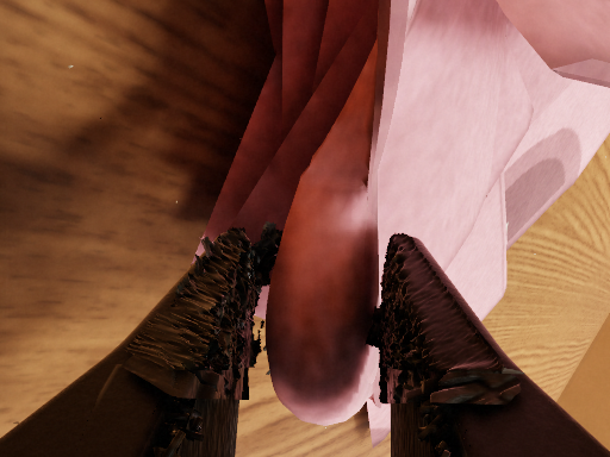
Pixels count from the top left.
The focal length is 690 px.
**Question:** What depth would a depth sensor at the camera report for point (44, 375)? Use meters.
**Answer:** 0.130 m

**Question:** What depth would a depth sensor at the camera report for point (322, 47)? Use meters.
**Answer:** 0.117 m

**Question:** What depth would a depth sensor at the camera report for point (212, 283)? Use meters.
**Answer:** 0.080 m

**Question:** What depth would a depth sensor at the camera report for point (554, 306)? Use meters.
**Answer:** 0.522 m

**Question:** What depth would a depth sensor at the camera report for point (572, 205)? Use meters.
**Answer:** 0.403 m

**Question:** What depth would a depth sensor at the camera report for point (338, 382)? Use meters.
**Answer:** 0.098 m

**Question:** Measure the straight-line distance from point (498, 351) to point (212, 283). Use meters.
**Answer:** 0.032 m

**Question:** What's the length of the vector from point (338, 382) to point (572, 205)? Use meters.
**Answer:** 0.342 m

